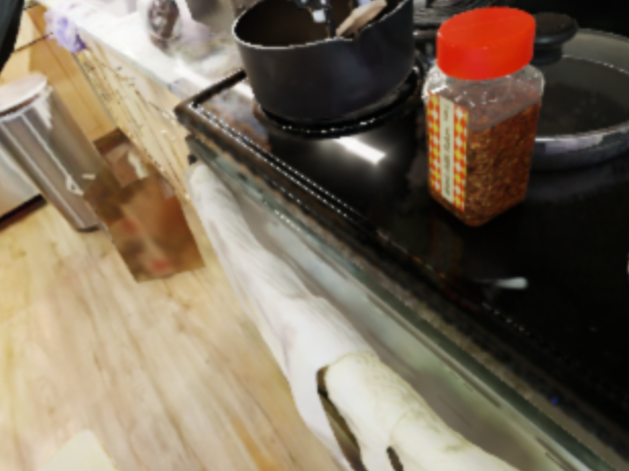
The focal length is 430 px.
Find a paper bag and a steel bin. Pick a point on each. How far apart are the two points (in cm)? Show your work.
Paper bag: at (145, 247), depth ≈ 155.0 cm
Steel bin: at (55, 143), depth ≈ 168.8 cm
Difference across the image ≈ 56.0 cm
Depth difference = 168.8 - 155.0 = 13.8 cm
Straight-line distance = √(difference across the image² + depth difference²) = √(56.0² + 13.8²) = 57.7 cm
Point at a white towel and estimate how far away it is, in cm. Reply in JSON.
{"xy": [312, 329], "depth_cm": 36.7}
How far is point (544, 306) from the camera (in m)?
0.278
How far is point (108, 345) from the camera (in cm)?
148.2
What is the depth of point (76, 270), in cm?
181.0
